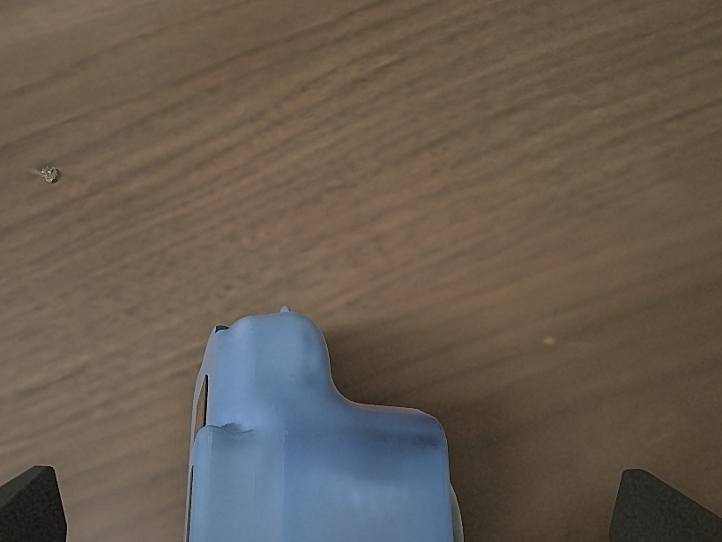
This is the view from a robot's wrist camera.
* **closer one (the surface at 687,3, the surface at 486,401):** The surface at 486,401
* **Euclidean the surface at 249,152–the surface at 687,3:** 13.0cm
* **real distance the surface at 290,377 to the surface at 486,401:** 6.9cm
